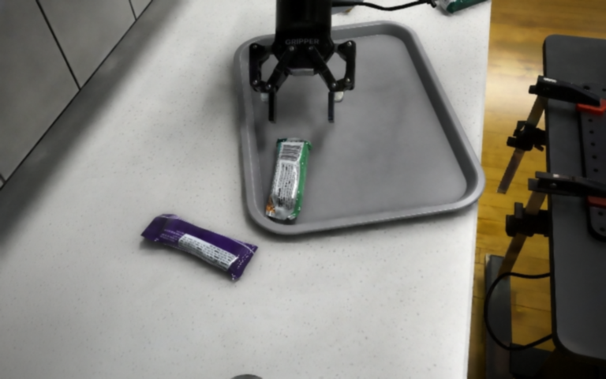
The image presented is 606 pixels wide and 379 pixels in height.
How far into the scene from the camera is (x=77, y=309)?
596 mm

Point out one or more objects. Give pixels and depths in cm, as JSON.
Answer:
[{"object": "purple chocolate bar", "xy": [222, 249], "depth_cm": 61.4}, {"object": "green chocolate bar", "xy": [287, 180], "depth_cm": 66.2}]

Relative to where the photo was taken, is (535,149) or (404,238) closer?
(404,238)

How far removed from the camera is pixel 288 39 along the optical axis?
0.693m

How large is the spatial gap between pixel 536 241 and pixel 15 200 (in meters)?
1.434

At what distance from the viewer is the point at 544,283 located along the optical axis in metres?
1.518

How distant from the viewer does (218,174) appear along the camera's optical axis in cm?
71.7

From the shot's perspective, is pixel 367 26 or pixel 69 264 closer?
pixel 69 264

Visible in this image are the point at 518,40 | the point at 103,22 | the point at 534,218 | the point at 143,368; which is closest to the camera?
the point at 143,368

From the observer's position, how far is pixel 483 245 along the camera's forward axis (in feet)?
5.287

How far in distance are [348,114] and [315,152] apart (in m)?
0.091

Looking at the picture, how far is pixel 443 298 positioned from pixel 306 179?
0.232 metres

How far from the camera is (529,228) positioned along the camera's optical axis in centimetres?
75.6

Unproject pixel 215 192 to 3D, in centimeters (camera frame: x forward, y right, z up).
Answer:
(69.7, -11.6, -0.4)

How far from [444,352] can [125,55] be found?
70.4cm

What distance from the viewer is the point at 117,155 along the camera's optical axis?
75.2cm

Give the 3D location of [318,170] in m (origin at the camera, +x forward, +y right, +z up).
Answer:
(0.708, 0.021, 0.026)

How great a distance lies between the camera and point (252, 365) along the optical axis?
0.543 m
